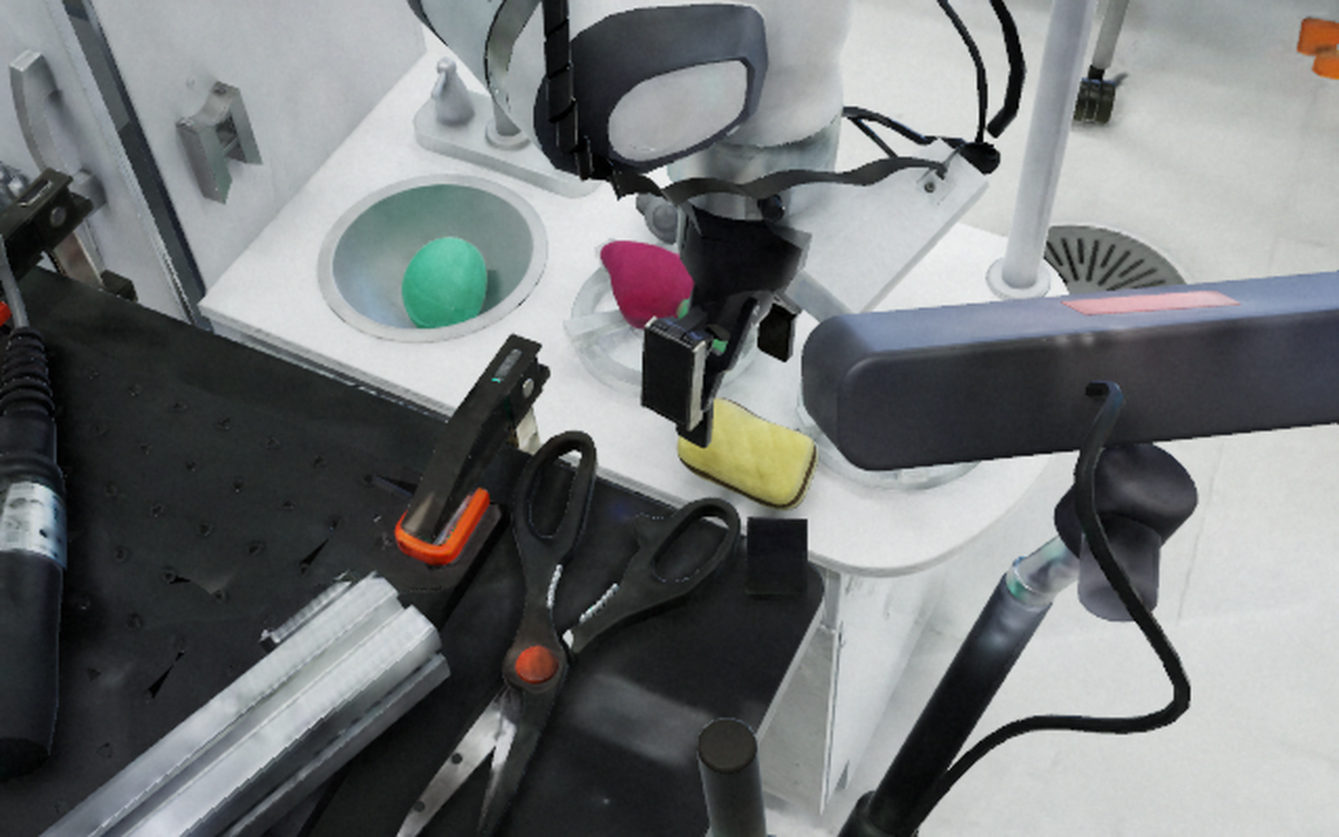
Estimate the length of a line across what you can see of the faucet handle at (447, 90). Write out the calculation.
Physical size ≈ 5.2 cm
Edges: (438, 60), (459, 125)
Apparent size = √((459 − 438)² + (125 − 60)²) = 68 px
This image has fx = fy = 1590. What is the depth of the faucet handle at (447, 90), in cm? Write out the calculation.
Distance = focal length × physical size ÷ apparent size = 1590 × 5.2 ÷ 68 = 121.6 cm
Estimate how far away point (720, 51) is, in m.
0.68
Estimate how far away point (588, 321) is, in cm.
106.3
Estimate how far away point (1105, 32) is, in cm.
178.6
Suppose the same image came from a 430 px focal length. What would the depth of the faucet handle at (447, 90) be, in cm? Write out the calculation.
Distance = focal length × physical size ÷ apparent size = 430 × 5.2 ÷ 68 = 32.9 cm
